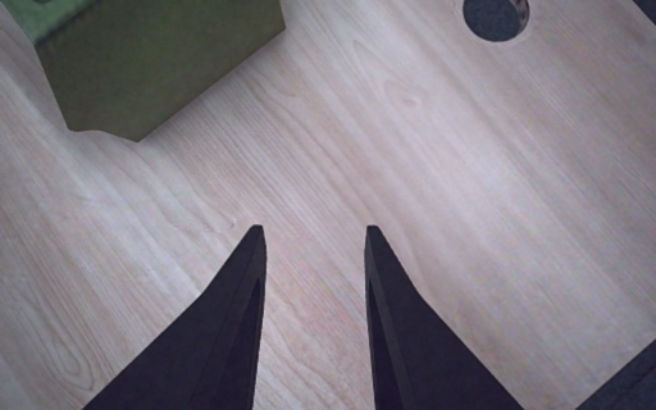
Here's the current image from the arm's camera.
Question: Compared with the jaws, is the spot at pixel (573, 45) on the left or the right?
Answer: right

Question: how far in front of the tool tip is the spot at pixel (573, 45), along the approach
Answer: 22.0 centimeters

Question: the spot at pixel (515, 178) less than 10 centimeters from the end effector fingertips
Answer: no

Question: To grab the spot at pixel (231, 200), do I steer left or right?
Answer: left

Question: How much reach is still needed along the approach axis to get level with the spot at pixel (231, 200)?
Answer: 12.9 centimeters

